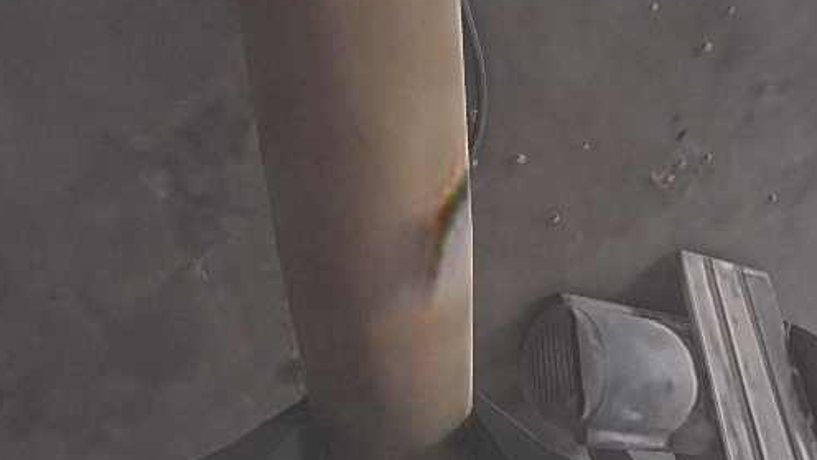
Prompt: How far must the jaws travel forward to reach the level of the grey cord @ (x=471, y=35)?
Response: About 16.0 centimetres.

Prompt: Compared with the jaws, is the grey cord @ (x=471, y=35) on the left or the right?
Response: Pretty sure it's right.

